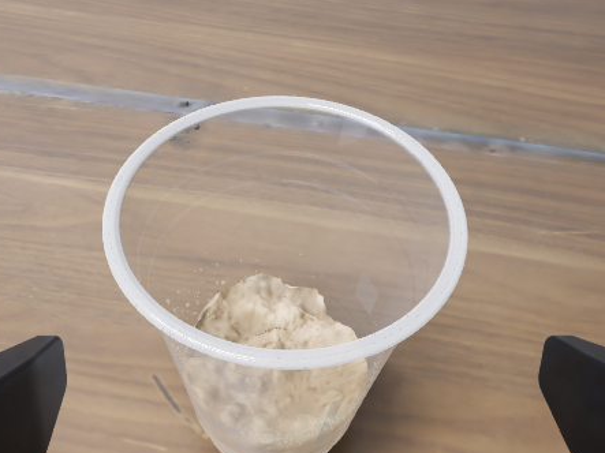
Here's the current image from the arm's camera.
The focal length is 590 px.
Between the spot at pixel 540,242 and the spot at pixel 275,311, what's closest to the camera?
That's the spot at pixel 275,311.
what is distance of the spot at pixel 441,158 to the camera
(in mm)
362 millimeters or so.
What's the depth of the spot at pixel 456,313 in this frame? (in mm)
Roughly 288 millimeters from the viewpoint.
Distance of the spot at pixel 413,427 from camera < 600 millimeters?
Yes
